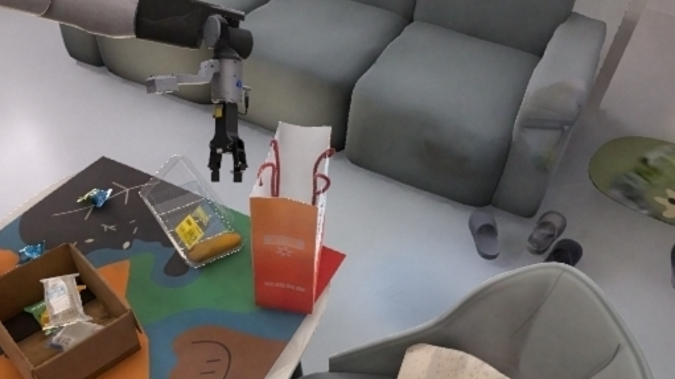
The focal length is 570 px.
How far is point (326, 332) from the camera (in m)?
1.835
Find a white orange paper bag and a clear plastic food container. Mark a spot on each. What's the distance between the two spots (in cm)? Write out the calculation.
White orange paper bag: at (285, 201), depth ≈ 82.9 cm
Clear plastic food container: at (188, 205), depth ≈ 104.7 cm
Difference across the image ≈ 20.6 cm
Depth difference = 104.7 - 82.9 = 21.8 cm
Total distance = sqrt(difference across the image^2 + depth difference^2) = sqrt(20.6^2 + 21.8^2) = 30.0 cm
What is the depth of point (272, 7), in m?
2.598
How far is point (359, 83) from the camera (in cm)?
222.3
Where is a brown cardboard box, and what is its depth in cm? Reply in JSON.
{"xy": [81, 362], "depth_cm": 82.4}
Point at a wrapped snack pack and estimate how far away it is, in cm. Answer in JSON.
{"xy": [69, 297], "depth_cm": 87.5}
